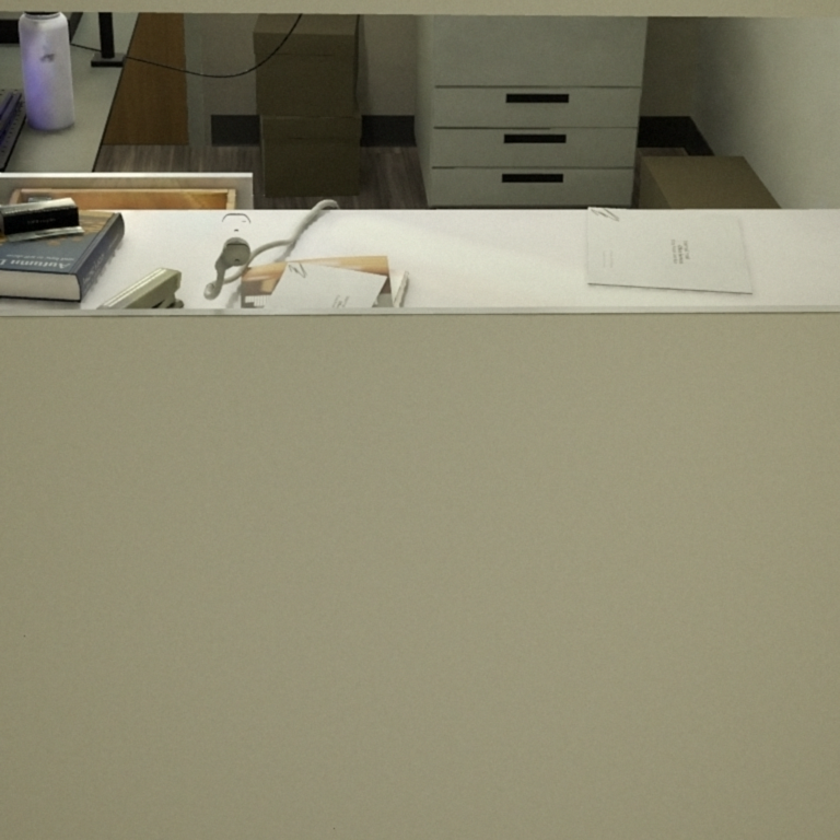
Query: Determine the physical width of the white bottle at [51, 42].
Result: about 9 cm
Query: In this image, which is closer: the white bottle at [51, 42] or the large envelope at [678, 242]?
Result: the large envelope
Query: Estimate depth: the hardcover book at [33, 269].
Result: about 231 cm
Query: I need the actual distance from the power cord at [231, 252] to the hardcover book at [33, 269], not the on-screen one.
Result: about 41 cm
